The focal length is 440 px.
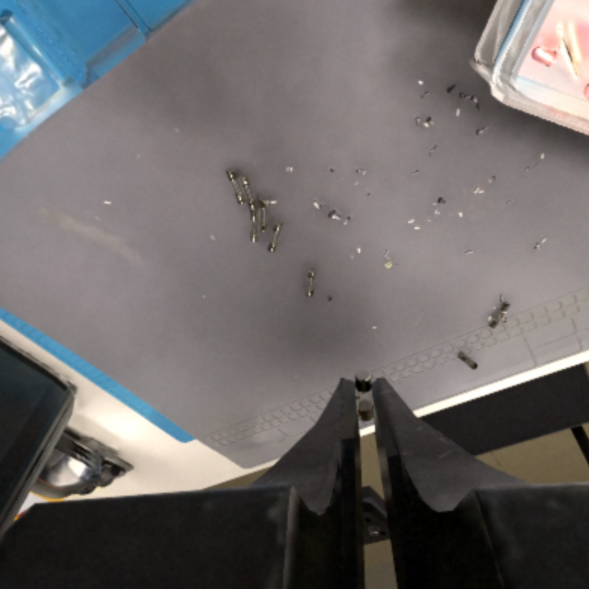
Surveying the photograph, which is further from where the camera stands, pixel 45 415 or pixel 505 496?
pixel 45 415

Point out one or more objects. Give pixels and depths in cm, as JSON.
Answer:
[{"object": "small clear plastic bag", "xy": [0, 61], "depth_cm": 20.1}]

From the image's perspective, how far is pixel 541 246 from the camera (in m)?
0.245

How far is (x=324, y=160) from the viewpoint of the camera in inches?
8.80

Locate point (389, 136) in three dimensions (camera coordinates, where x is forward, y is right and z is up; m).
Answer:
(0.214, 0.049, 0.079)

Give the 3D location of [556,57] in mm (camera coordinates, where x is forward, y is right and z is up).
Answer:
(115, 74, 66)

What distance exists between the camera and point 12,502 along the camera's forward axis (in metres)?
0.299

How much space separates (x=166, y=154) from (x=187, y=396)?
0.201 meters

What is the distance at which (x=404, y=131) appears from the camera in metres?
0.212

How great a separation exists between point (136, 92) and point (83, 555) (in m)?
0.211

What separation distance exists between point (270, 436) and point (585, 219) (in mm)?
287

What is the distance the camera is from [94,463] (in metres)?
0.405

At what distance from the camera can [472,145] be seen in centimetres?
21.3

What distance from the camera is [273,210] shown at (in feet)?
0.798

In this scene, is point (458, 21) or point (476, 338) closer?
point (458, 21)

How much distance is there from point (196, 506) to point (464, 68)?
21.6cm

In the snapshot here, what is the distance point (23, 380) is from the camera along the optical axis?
328mm

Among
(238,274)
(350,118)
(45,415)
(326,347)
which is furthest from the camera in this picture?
(45,415)
